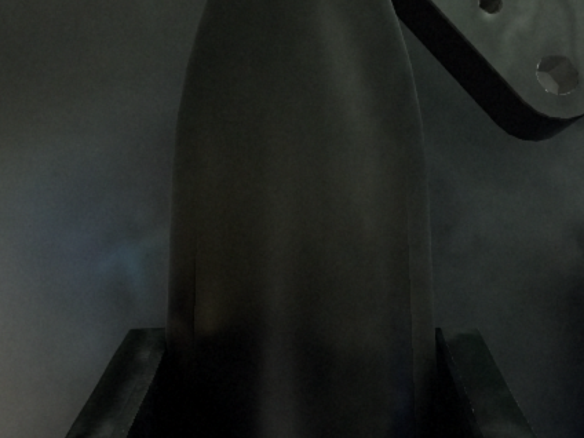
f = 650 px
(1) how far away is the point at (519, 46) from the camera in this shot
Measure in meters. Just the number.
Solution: 0.166
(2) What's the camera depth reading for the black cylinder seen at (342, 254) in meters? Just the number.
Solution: 0.080
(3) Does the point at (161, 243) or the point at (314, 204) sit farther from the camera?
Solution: point at (161, 243)
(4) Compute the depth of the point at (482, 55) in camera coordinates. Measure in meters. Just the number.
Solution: 0.165
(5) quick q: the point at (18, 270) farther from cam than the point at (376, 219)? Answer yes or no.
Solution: yes
